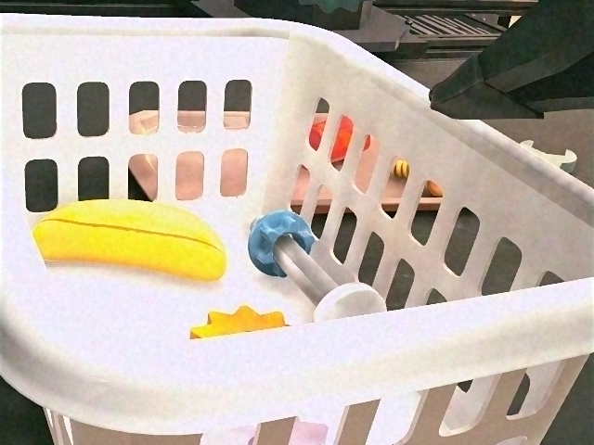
the spot at (418, 177) camera depth:
35 cm.
closer one (the spot at (419, 145), the spot at (174, 89)):
The spot at (419, 145).
the spot at (309, 0) vs the yellow toy at (76, 237) depth delta:
8 cm.
the grey bolt at (282, 252) range from camera:
41 cm.
the spot at (573, 259) z-depth:
28 cm.
measured depth of the spot at (449, 3):
106 cm.
lens-to-spot at (155, 304) distance:
39 cm.
